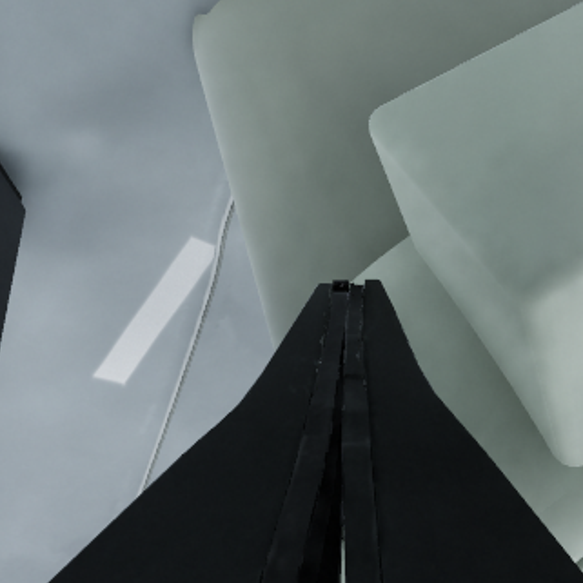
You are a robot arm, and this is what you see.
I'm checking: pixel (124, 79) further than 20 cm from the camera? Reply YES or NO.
YES
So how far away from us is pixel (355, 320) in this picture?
0.083 m
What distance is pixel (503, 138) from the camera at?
0.082 m
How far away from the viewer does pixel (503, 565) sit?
0.045 m
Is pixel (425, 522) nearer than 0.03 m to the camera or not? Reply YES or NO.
NO
